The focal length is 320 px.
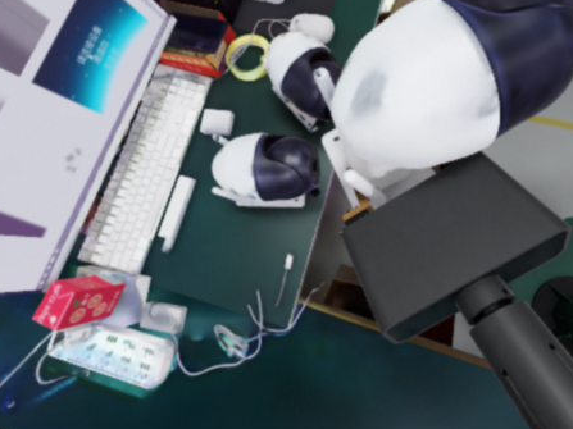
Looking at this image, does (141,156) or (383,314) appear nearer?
(383,314)

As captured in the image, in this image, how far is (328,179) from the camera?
64.4 centimetres

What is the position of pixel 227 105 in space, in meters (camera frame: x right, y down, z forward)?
(-0.122, -0.258, 0.719)

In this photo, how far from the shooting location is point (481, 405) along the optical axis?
553mm

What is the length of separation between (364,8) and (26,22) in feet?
1.99

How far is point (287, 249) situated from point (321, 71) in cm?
47.2

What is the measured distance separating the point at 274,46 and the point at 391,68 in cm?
40.1

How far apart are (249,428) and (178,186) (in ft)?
1.57

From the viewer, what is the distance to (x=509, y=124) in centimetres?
17.8

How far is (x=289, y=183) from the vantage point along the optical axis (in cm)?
48.2

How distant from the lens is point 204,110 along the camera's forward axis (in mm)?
709

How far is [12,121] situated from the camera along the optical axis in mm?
499

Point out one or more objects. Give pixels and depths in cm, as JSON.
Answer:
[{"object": "white keyboard", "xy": [155, 176], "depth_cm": 72.6}]

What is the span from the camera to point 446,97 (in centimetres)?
16.0

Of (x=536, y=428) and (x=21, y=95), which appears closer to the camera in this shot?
(x=536, y=428)

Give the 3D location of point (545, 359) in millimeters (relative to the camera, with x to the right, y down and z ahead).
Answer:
(141, 76, 162)

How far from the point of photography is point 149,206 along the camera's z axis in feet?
2.38

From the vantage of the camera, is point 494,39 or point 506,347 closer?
point 494,39
